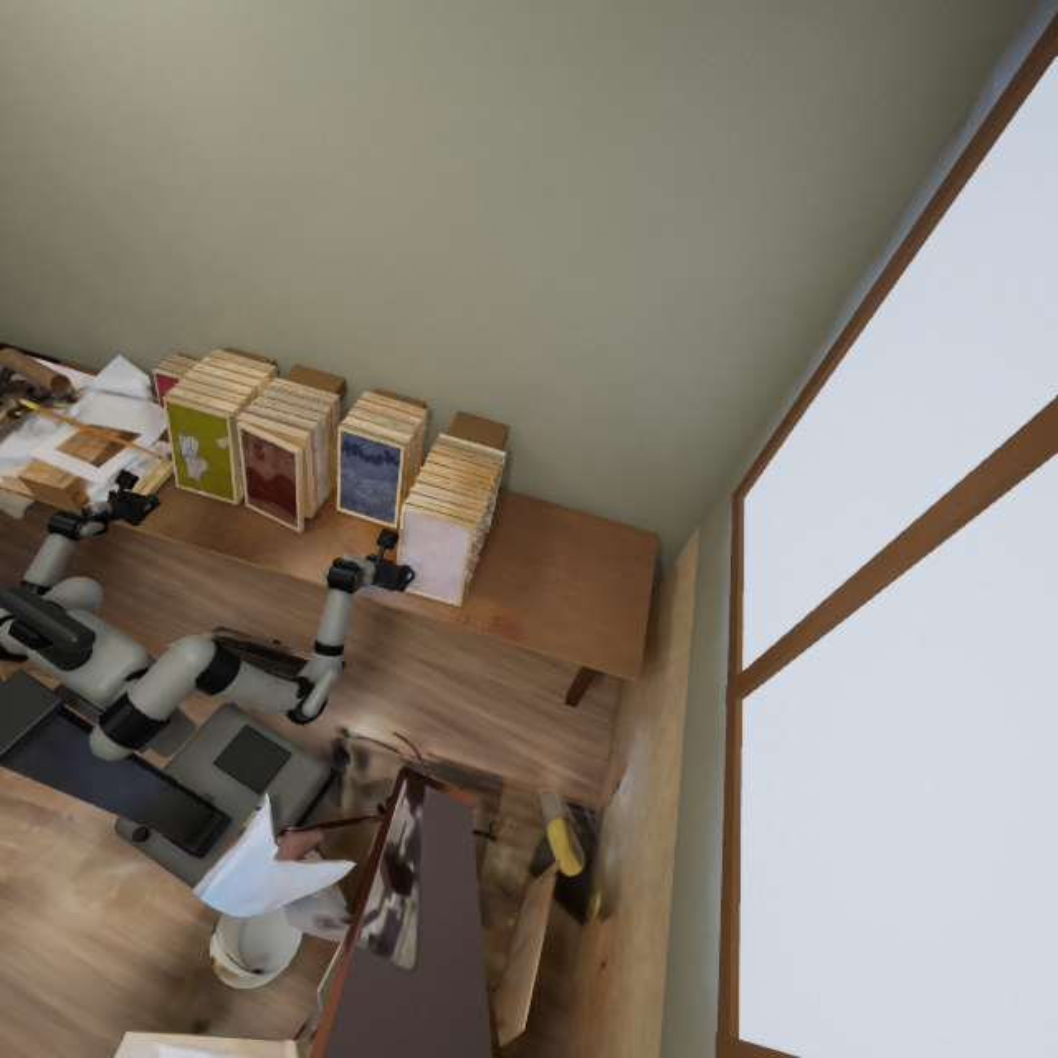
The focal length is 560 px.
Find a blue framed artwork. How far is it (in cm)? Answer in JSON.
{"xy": [371, 498], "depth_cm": 176.8}
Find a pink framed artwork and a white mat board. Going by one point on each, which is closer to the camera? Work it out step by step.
Pink framed artwork: at (428, 551), depth ≈ 157.6 cm
White mat board: at (144, 425), depth ≈ 178.2 cm
Compare the depths: 157.6 < 178.2
Answer: pink framed artwork
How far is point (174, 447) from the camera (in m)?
1.708
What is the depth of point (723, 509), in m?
1.663
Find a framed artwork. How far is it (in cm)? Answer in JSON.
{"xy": [195, 424], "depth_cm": 164.9}
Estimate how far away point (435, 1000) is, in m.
1.069
